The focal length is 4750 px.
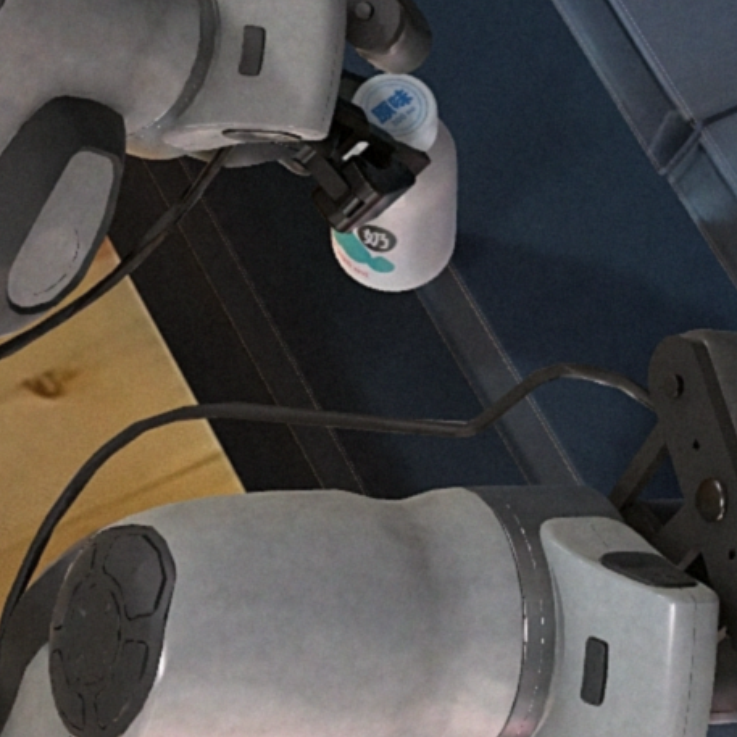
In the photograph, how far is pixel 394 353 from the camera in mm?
2740

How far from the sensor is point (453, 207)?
221.3cm

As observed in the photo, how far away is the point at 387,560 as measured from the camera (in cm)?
148.7

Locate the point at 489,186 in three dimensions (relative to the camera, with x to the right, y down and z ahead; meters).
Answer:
(0.059, -0.088, 2.305)

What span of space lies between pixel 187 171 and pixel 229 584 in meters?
1.349

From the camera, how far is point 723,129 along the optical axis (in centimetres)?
185.1

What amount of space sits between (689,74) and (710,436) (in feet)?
1.251

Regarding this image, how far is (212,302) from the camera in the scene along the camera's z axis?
3207 mm

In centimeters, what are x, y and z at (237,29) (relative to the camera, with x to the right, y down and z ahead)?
(-5.4, -14.0, 196.0)

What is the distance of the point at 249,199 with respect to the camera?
2.788 metres

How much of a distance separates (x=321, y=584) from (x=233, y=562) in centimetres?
2.9

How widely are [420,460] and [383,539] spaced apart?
1216 mm

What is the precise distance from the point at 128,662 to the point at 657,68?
49.3 cm

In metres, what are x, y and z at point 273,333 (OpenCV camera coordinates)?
(-0.055, -0.021, 2.754)

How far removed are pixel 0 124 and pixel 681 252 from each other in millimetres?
508

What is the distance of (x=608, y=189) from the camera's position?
2305mm

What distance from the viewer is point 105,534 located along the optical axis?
149.2 centimetres

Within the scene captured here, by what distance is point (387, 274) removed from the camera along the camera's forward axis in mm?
2228
